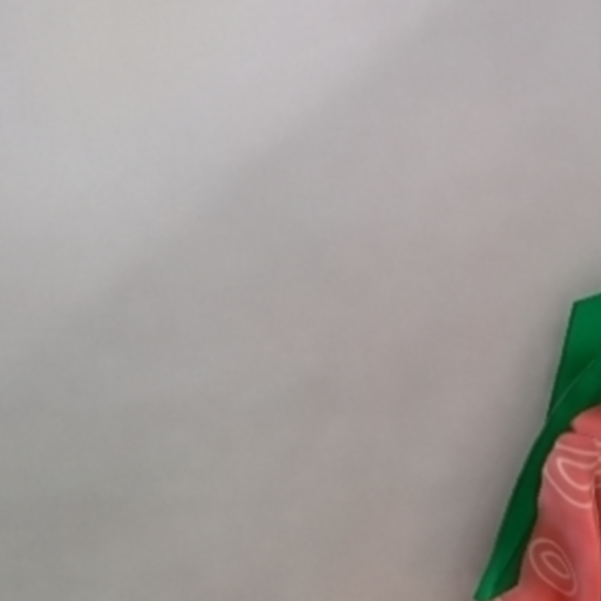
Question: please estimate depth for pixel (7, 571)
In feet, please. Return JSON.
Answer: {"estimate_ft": 4.4}

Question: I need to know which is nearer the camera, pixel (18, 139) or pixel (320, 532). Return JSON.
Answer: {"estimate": "pixel (18, 139)"}

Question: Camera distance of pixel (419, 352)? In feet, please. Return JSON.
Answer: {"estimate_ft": 4.2}

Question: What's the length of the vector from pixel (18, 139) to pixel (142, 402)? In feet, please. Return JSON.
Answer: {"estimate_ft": 0.6}

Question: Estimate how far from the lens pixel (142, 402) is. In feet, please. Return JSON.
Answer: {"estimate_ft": 4.2}

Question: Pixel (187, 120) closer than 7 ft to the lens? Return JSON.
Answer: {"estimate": true}

